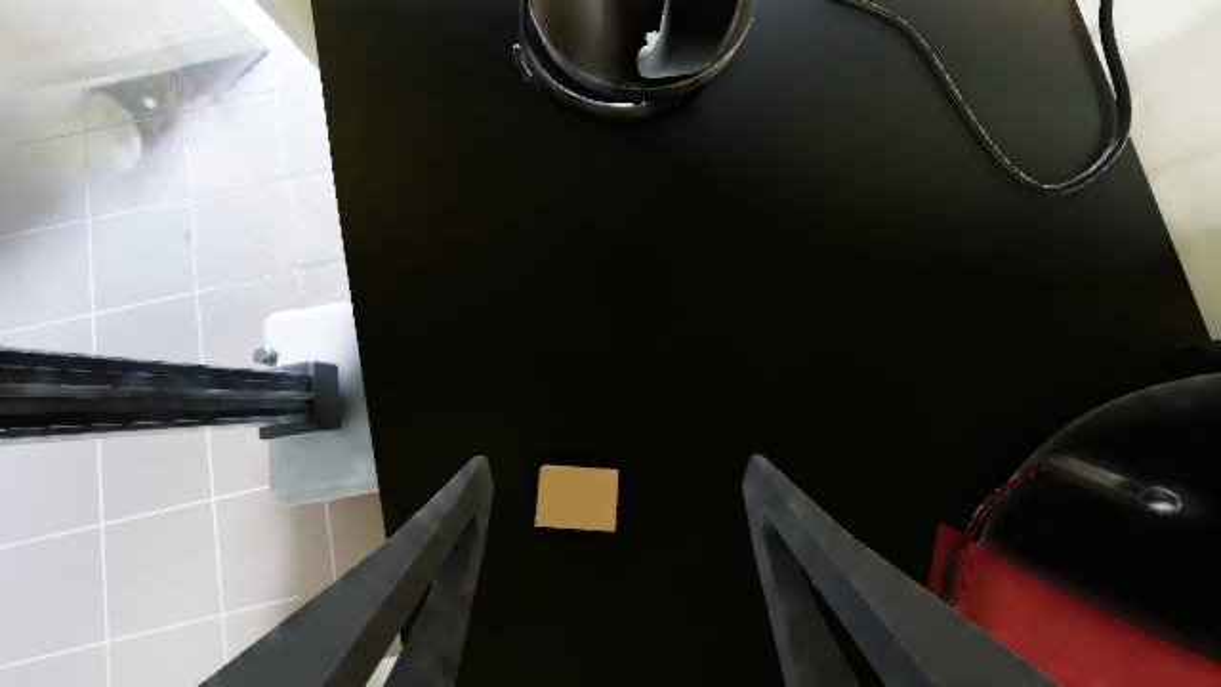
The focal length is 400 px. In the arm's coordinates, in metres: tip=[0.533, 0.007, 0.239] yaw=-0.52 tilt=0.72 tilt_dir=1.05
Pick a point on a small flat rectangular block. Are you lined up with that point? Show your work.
Small flat rectangular block: pixel (596, 497)
Spot straight below the gripper: (614, 431)
Offset right in the image ≈ -0.010 m
Offset up in the image ≈ -0.038 m
Image right, in the arm's axes = (cos(yaw), sin(yaw)) = (cos(-0.52), sin(-0.52)) = (0.868, -0.497)
Image up, in the arm's axes = (-sin(yaw), cos(yaw)) = (0.497, 0.868)
Move = offset right × image right + offset up × image up = -0.010 × (0.868, -0.497) + (-0.038) × (0.497, 0.868) = (-0.028, -0.028) m
Target = tip + move = (0.533, 0.007) + (-0.028, -0.028) = (0.505, -0.021) m
Distance to move = √((-0.028)² + (-0.028)²) = 0.040 m
Lined up (within 0.02 m)? 0.040 ≥ 0.02, so no
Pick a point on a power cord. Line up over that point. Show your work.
Power cord: pixel (1120, 90)
Spot straight below the gripper: (614, 431)
Offset right in the image ≈ 0.351 m
Offset up in the image ≈ 0.232 m
Image right, in the arm's axes = (cos(yaw), sin(yaw)) = (cos(-0.52), sin(-0.52)) = (0.868, -0.497)
Image up, in the arm's axes = (-sin(yaw), cos(yaw)) = (0.497, 0.868)
Move = offset right × image right + offset up × image up = 0.351 × (0.868, -0.497) + 0.232 × (0.497, 0.868) = (0.420, 0.027) m
Target = tip + move = (0.533, 0.007) + (0.420, 0.027) = (0.953, 0.034) m
Distance to move = √(0.420² + 0.027²) = 0.421 m
Lined up before the move (within 0.02 m)? 0.421 ≥ 0.02, so no
